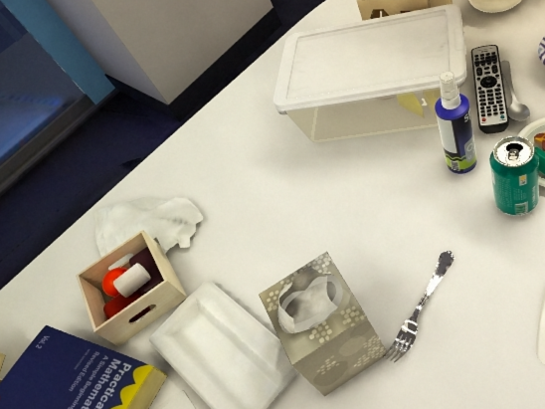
Depth reading at the small wooden box @ (159, 301), in cm?
=> 89.8 cm
Using depth, how far is the crumpled white sheet @ (112, 229) from the small wooden box @ (159, 301), in cm?
=> 22.6 cm
the crumpled white sheet @ (112, 229) vs the spot at (322, 376), which is further away
=> The crumpled white sheet @ (112, 229)
Figure out whether the spot at (478, 61) or the spot at (318, 261) is nearer the camera.
=> The spot at (318, 261)
Please report the distance between the lens and the spot at (467, 218). Use cm.
=> 79.8 cm
Give me the range from the camera to the spot at (467, 370). Use cm.
=> 67.3 cm
